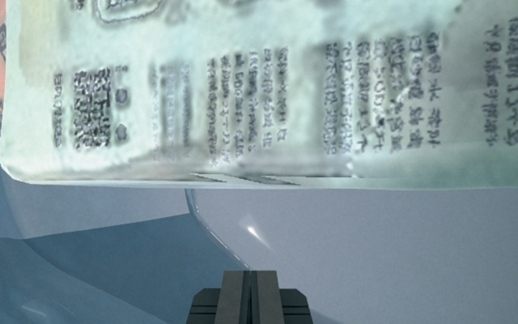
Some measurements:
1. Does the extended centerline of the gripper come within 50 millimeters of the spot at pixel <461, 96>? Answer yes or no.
no
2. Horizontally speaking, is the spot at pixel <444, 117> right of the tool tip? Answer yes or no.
yes
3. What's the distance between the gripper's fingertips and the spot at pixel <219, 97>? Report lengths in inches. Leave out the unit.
2.8
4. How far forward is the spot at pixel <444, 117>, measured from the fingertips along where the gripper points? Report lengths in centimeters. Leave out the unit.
0.7
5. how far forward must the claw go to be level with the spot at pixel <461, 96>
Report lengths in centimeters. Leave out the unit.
0.6
